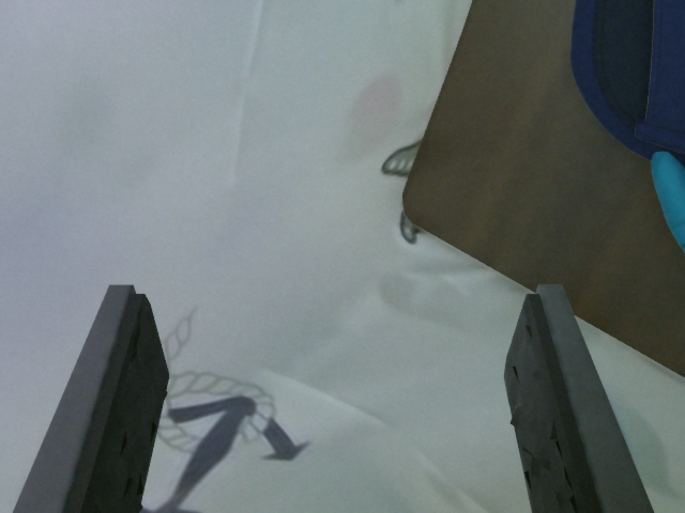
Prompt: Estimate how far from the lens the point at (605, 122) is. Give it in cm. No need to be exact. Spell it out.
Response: Fifty-one centimetres.

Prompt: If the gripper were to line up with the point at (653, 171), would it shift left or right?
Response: Right.

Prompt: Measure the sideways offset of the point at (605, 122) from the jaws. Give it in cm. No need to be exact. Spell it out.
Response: Right twenty centimetres.

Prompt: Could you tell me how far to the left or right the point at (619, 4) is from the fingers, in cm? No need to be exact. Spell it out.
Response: Right nineteen centimetres.

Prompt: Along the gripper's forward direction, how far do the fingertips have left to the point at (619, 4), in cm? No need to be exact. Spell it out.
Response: Thirty-seven centimetres.

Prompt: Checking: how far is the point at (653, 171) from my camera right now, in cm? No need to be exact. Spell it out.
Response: Fifty centimetres.

